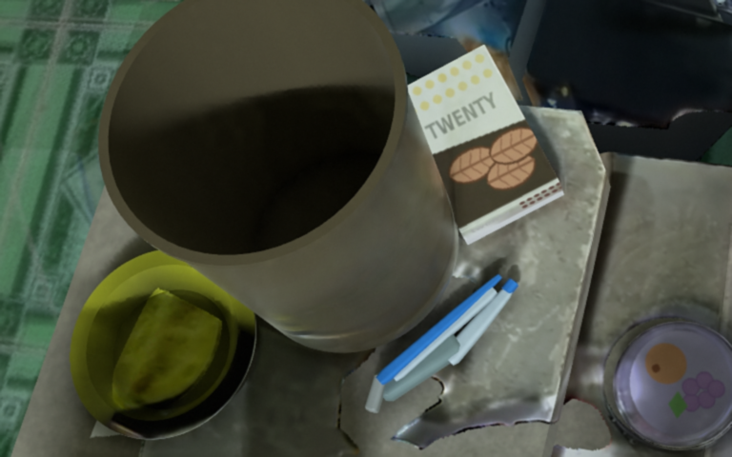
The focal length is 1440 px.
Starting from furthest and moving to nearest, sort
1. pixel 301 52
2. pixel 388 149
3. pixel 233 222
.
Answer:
pixel 233 222 → pixel 301 52 → pixel 388 149

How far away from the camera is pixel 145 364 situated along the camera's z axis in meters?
0.816

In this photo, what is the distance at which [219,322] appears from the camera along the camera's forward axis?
81.2 cm

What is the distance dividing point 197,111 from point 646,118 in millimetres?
359

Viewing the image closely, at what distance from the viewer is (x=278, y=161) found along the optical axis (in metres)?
0.812

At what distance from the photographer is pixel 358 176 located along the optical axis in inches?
32.31

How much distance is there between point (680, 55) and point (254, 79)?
35.7 cm

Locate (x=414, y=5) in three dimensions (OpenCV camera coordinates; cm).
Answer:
(3.5, -16.4, 106.2)

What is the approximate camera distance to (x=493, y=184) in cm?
78.4

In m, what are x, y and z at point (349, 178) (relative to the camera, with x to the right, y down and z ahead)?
(-0.009, -0.028, 0.822)

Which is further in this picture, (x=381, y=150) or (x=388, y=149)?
(x=381, y=150)

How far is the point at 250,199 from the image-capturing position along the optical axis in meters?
0.810

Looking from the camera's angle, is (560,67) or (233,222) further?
(560,67)

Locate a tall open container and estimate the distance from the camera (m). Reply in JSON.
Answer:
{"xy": [336, 207], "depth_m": 0.818}

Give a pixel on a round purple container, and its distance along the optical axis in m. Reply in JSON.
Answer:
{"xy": [652, 380], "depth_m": 0.759}

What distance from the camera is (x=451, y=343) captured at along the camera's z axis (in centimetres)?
76.5

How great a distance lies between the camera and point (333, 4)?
26.69 inches

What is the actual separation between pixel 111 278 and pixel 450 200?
0.656 feet

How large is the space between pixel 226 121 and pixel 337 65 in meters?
0.069
